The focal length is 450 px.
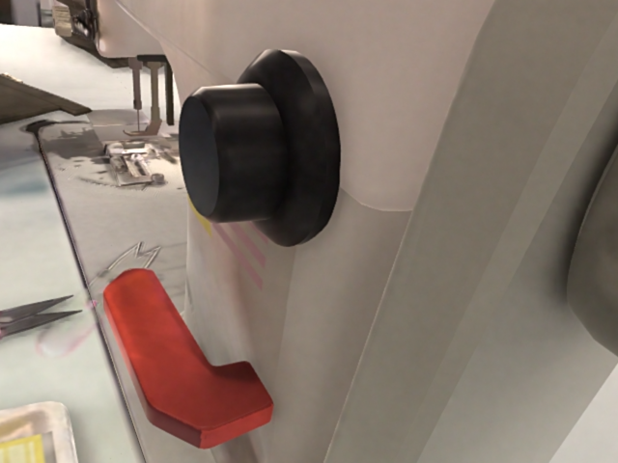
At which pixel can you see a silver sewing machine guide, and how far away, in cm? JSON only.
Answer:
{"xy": [110, 151], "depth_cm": 44.0}

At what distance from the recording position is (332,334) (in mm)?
122

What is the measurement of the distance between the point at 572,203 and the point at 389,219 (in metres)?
0.05

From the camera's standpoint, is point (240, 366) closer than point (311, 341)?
No

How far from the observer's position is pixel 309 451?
5.94 inches

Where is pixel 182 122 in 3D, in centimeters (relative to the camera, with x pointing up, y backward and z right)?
(2.7, -11.2, -3.1)

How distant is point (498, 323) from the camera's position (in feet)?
0.24

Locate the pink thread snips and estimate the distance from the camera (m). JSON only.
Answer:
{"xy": [13, 315], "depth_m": 0.251}

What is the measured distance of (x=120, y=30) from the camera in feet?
1.24

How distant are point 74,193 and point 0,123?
16.6 centimetres

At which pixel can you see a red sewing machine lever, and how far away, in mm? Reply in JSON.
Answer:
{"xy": [140, 332], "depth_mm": 166}

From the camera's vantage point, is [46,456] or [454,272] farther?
[46,456]

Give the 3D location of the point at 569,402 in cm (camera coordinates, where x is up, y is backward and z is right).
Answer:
(-5.6, -14.3, 8.5)

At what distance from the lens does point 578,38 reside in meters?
0.05

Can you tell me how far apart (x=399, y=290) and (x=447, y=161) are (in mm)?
27

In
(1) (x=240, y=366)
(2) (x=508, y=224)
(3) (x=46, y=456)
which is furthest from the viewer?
(3) (x=46, y=456)

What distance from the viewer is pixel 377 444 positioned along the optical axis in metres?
0.10

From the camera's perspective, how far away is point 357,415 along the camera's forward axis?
0.10m

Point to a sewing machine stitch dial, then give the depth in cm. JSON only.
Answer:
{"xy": [253, 142], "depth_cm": 9.6}

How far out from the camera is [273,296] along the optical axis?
0.14 m
